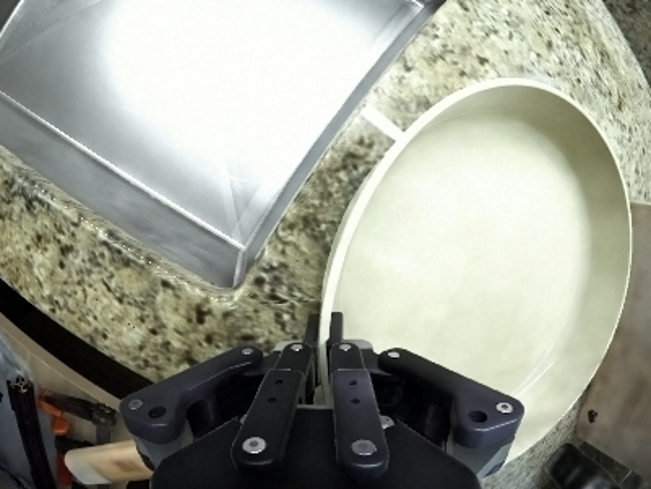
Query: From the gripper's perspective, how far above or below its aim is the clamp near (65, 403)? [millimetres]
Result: Down 133 mm
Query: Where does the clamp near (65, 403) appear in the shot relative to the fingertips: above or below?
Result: Below
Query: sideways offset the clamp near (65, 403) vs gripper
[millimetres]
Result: Left 311 mm
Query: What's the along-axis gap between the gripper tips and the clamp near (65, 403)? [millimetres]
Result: ~39 mm
